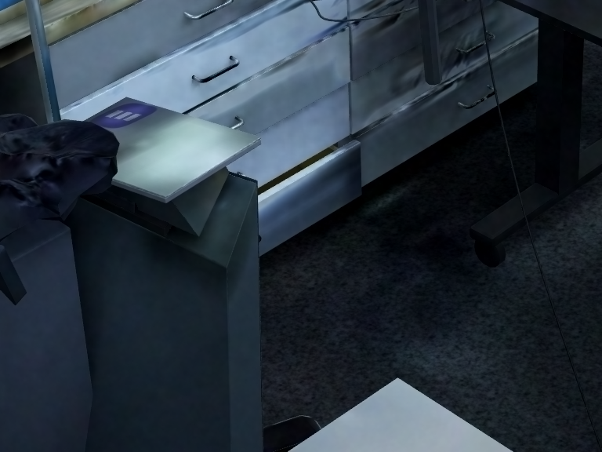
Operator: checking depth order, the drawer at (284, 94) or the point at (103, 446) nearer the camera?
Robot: The point at (103, 446).
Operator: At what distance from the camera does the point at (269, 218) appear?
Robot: ~4.28 meters.
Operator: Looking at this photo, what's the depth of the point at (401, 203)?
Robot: ~4.62 meters.
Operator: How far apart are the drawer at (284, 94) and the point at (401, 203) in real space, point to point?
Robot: ~0.56 meters.
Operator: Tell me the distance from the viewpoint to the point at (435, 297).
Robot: ~4.34 meters.
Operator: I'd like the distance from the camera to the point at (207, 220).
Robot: ~3.35 meters.
